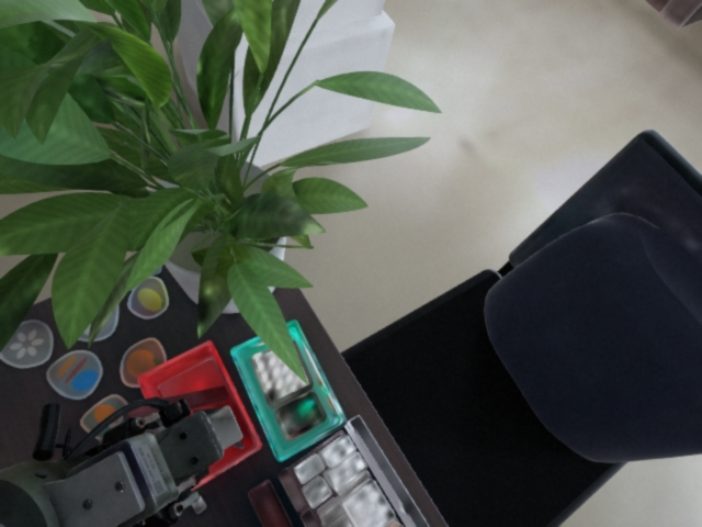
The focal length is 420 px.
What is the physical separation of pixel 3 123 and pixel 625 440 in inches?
32.00

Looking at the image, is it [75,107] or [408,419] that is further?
[408,419]

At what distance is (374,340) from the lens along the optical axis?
871 mm

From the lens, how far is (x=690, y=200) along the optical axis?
58.6 cm

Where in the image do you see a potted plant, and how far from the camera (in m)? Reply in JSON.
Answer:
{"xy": [228, 226], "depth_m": 0.383}

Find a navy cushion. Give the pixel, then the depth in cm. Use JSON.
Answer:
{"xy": [624, 373], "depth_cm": 61.5}

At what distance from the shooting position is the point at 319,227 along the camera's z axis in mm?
332

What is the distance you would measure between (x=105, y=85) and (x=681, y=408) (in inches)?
29.75

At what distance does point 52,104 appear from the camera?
0.533 ft

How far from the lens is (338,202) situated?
1.492 ft

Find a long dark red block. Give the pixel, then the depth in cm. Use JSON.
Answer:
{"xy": [264, 497], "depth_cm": 49.1}

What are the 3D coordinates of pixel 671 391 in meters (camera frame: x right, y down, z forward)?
(0.437, 0.174, 0.573)

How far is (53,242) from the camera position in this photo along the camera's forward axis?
0.293 meters

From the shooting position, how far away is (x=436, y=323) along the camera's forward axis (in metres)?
0.900

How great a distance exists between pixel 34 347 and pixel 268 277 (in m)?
0.351

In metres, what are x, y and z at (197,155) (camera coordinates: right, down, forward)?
(-0.100, -0.070, 0.274)

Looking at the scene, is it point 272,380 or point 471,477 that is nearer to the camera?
point 272,380

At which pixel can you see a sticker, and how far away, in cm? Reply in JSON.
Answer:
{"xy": [77, 383], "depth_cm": 53.4}

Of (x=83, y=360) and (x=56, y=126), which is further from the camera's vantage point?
(x=83, y=360)

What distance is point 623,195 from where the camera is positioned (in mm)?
666

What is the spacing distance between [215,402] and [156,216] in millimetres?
310
